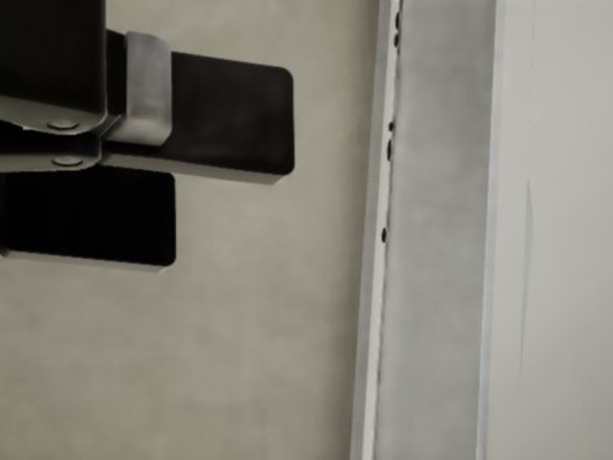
Operator: Find the real distance, not the image one, between pixel (561, 340) and pixel (391, 215). Use a full sentence.
Robot: The estimated distance from pixel (391, 215) to pixel (561, 340) is 27.1 cm.
Operator: Estimate the distance between the camera and pixel (573, 263). Use a full sentence.
Robot: Seen from the camera, pixel (573, 263) lies at a depth of 21.1 cm.
Operator: Compared with pixel (7, 39), is pixel (391, 215) farther from the camera? Yes or no?
Robot: yes
